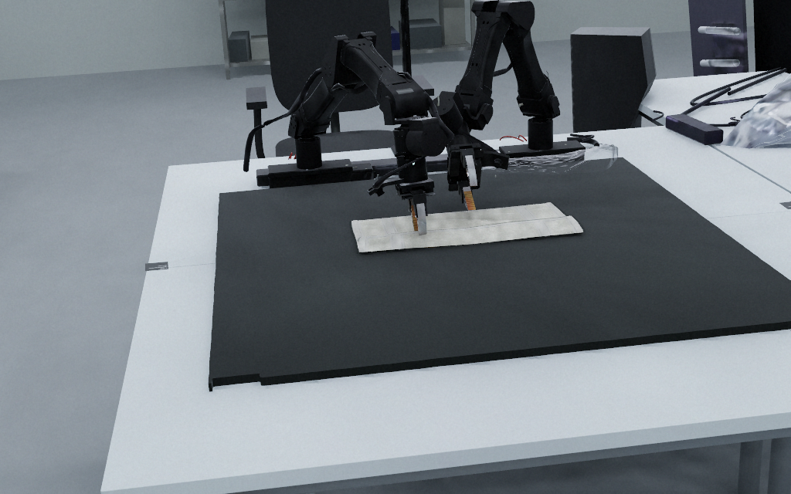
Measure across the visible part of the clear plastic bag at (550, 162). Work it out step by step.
Actual span ≈ 33.0 cm
Endpoints: (482, 170), (617, 155)
Span in the image = √((617 - 482)² + (170 - 155)²) = 136 px
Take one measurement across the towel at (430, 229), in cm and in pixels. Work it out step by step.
Actual span ≈ 45.0 cm
Endpoints: (353, 237), (574, 217)
Span in the image = √((574 - 353)² + (237 - 217)²) = 222 px
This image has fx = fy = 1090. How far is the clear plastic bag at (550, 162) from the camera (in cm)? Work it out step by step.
Distance = focal length · actual span / span in the image = 1090 · 33.0 / 136 = 264.5 cm
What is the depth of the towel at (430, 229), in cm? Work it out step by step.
Distance = focal length · actual span / span in the image = 1090 · 45.0 / 222 = 220.9 cm
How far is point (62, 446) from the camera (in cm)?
295.5
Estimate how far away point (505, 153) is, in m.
2.631
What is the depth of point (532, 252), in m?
2.077
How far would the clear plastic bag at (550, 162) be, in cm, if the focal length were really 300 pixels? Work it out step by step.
Distance = focal length · actual span / span in the image = 300 · 33.0 / 136 = 72.8 cm
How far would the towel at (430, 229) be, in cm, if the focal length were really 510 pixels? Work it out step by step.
Distance = focal length · actual span / span in the image = 510 · 45.0 / 222 = 103.4 cm
